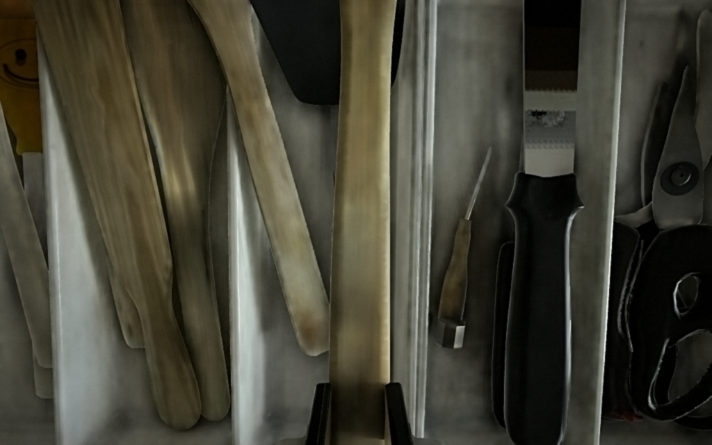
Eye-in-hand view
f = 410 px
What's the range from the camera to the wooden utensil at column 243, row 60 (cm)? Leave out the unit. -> 19.4
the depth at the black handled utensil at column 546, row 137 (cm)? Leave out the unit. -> 19.2
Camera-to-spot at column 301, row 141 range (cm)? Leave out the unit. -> 24.4
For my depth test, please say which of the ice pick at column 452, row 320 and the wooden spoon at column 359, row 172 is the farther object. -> ice pick
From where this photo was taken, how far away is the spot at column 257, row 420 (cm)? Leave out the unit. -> 23.7
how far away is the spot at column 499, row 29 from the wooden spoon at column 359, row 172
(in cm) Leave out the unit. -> 15.5
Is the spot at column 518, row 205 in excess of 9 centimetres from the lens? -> Yes
